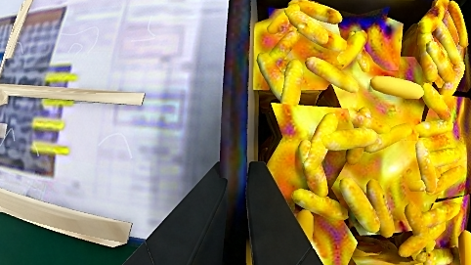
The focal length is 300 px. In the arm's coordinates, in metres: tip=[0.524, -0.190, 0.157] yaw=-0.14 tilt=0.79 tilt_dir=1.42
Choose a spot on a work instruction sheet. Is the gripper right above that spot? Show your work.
Work instruction sheet: at (168, 154)
Spot straight below the gripper: (254, 183)
Gap right in the image ≈ -0.054 m
Gap up in the image ≈ 0.017 m
Image right, in the arm's axes = (cos(yaw), sin(yaw)) = (cos(-0.14), sin(-0.14)) = (0.990, -0.140)
Image up, in the arm's axes = (-sin(yaw), cos(yaw)) = (0.140, 0.990)
Move = gap right * image right + gap up * image up = -0.054 * (0.990, -0.140) + 0.017 * (0.140, 0.990) = (-0.051, 0.024) m
New position = tip + move = (0.524, -0.190) + (-0.051, 0.024) = (0.473, -0.166) m
Distance to move = sqrt((-0.051)^2 + 0.024^2) = 0.056 m
Lined up (within 0.02 m)? 0.056 >= 0.02, so no
